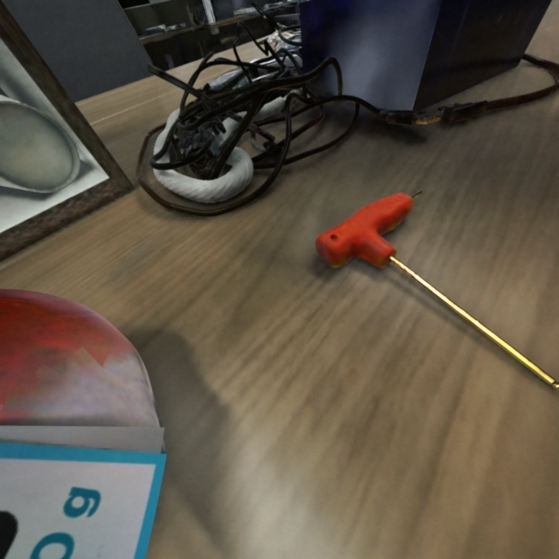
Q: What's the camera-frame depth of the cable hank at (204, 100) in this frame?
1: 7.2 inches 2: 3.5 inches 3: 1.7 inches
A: 1: 7.2 inches
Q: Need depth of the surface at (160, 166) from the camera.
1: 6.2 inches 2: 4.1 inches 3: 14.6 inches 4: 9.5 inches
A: 1: 6.2 inches
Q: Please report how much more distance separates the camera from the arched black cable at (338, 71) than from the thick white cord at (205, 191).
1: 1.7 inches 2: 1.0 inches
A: 2: 1.0 inches
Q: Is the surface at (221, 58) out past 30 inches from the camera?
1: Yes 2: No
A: 2: No
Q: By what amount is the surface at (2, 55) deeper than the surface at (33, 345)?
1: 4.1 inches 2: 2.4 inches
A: 1: 4.1 inches
